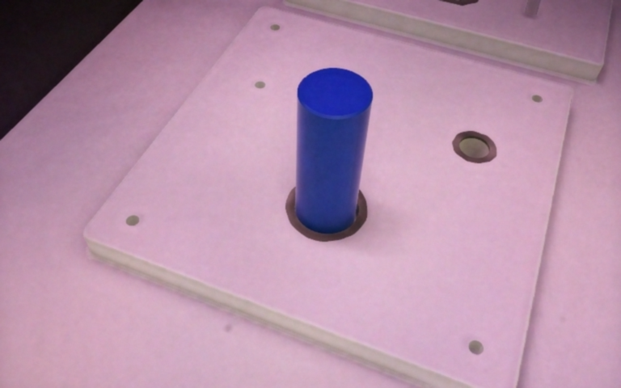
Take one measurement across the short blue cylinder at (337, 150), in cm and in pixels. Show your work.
Physical span ≈ 1.6 cm
Edge pixels: (296, 150), (364, 151)
Apparent span = √((364 - 296)² + (151 - 150)²) = 68 px
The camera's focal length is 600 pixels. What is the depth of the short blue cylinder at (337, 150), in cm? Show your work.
Depth = focal length × physical span / apparent span = 600 × 1.6 / 68 = 14.1 cm
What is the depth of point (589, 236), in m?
0.166
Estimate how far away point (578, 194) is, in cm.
17.5
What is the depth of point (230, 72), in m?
0.192
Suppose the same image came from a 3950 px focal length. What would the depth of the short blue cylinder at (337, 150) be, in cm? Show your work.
Depth = focal length × physical span / apparent span = 3950 × 1.6 / 68 = 92.9 cm
